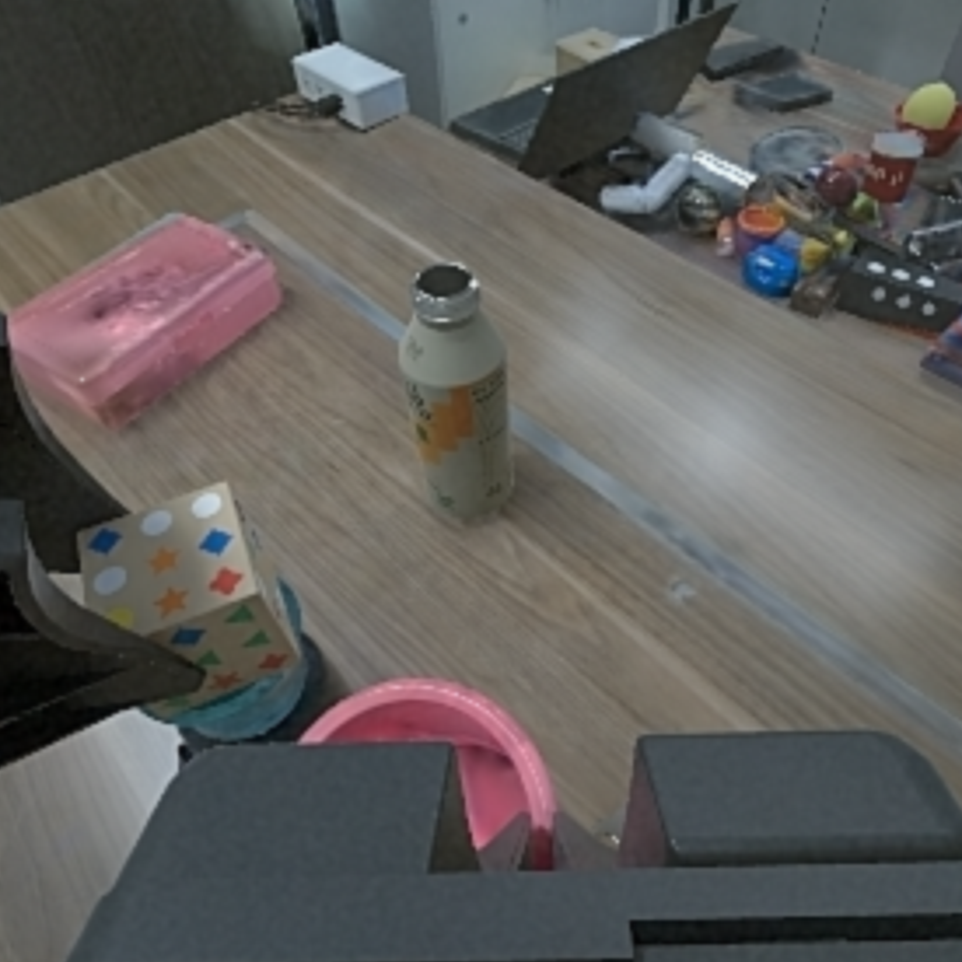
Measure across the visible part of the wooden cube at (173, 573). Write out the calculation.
Actual size: about 7.8 cm
Edges: (147, 507), (222, 695)
Size in pixels = sqrt((222 - 147)^2 + (695 - 507)^2) = 202 px
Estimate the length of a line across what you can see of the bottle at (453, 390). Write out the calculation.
Actual size: about 6.1 cm
Edges: (406, 393), (506, 387)
Size in pixels = sqrt((506 - 406)^2 + (393 - 387)^2) = 100 px
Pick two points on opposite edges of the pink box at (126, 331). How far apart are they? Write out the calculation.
Actual size: about 21.9 cm
Edges: (36, 388), (262, 247)
Size in pixels = sqrt((262 - 36)^2 + (388 - 247)^2) = 266 px
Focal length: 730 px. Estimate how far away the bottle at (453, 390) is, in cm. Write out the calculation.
Depth = focal length * actual size / size in pixels = 730 * 6.1 / 100 = 44.5 cm
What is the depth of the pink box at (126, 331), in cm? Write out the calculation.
Depth = focal length * actual size / size in pixels = 730 * 21.9 / 266 = 60.1 cm
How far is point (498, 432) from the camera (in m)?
0.470
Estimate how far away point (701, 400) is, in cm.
59.4
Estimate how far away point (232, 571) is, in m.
0.258
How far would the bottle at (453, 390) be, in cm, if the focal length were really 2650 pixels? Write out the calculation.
Depth = focal length * actual size / size in pixels = 2650 * 6.1 / 100 = 161.6 cm
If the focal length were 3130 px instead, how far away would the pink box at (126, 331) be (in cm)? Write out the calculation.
Depth = focal length * actual size / size in pixels = 3130 * 21.9 / 266 = 257.7 cm
